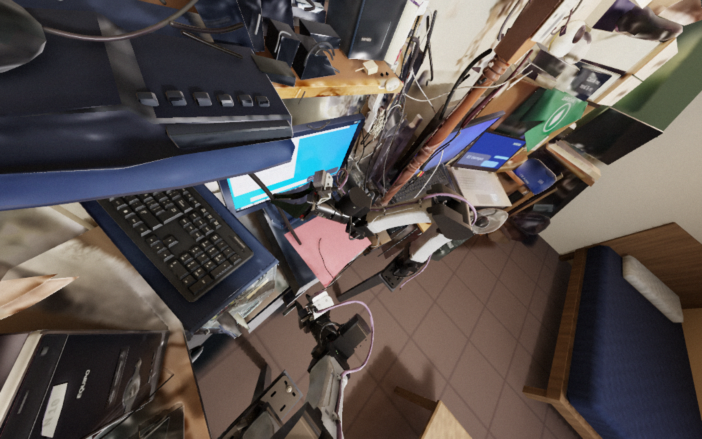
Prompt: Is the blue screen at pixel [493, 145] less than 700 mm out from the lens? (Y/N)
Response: N

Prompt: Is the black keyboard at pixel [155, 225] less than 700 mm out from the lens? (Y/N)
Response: Y

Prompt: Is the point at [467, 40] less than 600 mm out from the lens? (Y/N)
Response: N

